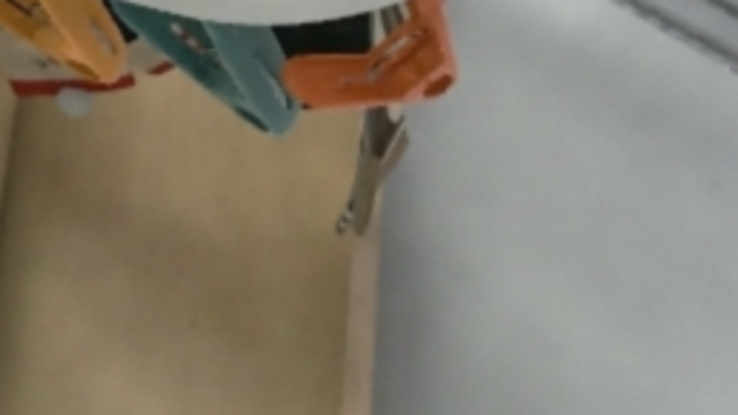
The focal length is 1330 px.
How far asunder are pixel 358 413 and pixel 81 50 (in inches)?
15.40

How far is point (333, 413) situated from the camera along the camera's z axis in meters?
0.726

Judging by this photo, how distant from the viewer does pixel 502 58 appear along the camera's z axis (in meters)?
0.800

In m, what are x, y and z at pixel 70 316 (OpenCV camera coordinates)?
(-0.169, 0.062, 0.743)

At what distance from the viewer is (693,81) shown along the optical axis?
2.608 feet

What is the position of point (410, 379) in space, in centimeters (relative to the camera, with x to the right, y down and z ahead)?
(2.1, 9.3, 73.9)

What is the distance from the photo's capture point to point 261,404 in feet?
2.387

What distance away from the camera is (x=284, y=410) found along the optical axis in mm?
727

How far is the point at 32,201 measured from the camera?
2.510 ft

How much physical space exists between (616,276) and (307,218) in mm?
171

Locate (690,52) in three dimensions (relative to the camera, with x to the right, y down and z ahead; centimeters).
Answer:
(18.4, -9.0, 80.1)

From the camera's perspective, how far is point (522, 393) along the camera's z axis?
29.00 inches

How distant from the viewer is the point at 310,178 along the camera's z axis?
2.524 feet

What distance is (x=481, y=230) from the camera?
2.513ft
